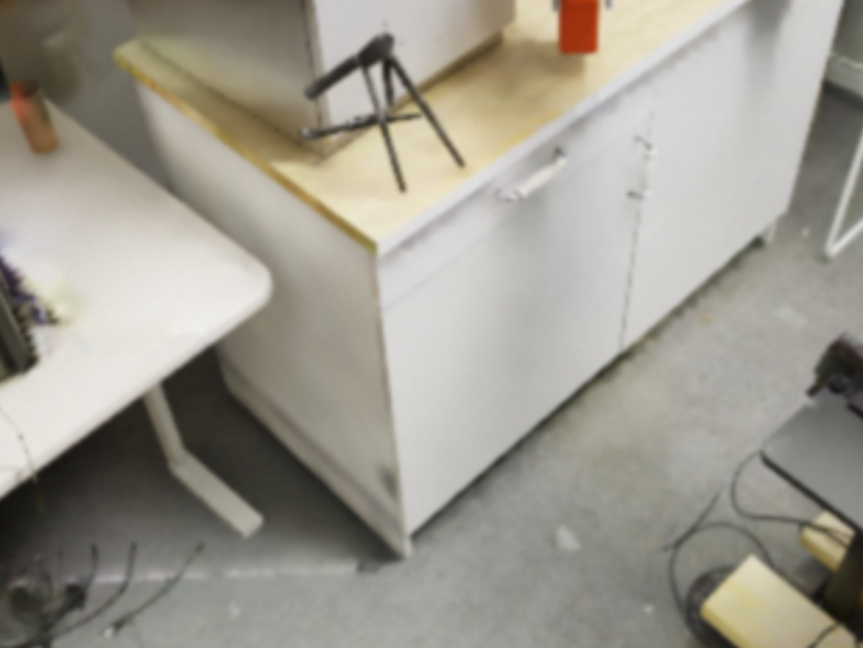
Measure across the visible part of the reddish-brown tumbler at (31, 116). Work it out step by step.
Physical size ≈ 12.5 cm
Opposite edges: (20, 81), (44, 153)
Apparent size = √((44 - 20)² + (153 - 81)²) = 76 px
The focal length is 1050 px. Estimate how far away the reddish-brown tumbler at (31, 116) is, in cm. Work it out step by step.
Distance = focal length · physical size / apparent size = 1050 · 12.5 / 76 = 172.7 cm
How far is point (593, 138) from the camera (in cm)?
164.0
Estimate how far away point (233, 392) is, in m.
2.310
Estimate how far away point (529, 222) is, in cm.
163.8
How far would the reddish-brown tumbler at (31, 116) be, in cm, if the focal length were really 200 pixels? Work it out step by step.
Distance = focal length · physical size / apparent size = 200 · 12.5 / 76 = 32.9 cm
